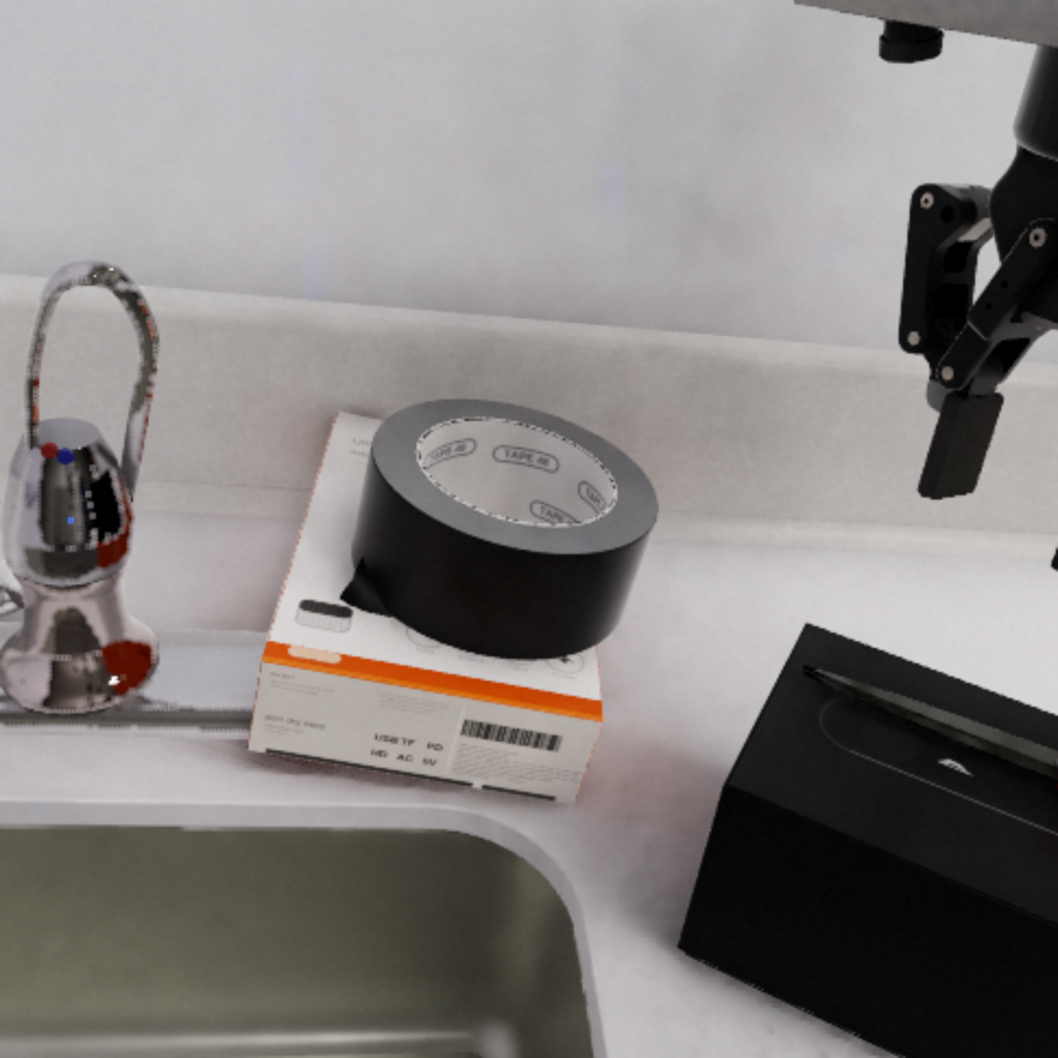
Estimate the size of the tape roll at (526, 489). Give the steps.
True size ≈ 11.0 cm
Edges: (360, 495), (641, 565)
Apparent size = √((641 − 360)² + (565 − 495)²) = 290 px
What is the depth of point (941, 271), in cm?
41.0
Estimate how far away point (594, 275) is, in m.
0.573
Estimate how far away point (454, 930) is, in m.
0.466
